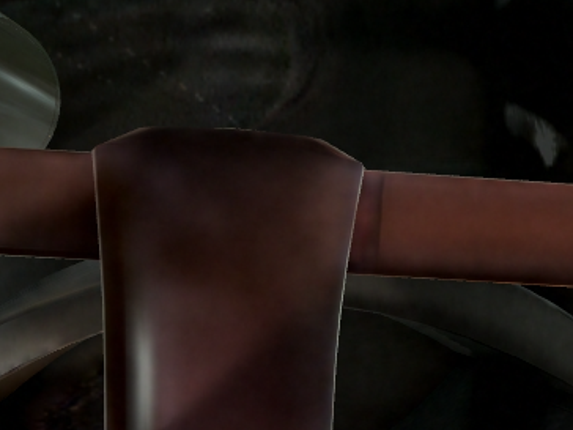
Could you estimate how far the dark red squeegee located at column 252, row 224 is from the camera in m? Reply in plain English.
It's 0.076 m away.
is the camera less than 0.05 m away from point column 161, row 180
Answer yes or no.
No.
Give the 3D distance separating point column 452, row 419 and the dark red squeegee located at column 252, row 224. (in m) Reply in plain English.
0.179 m or so.
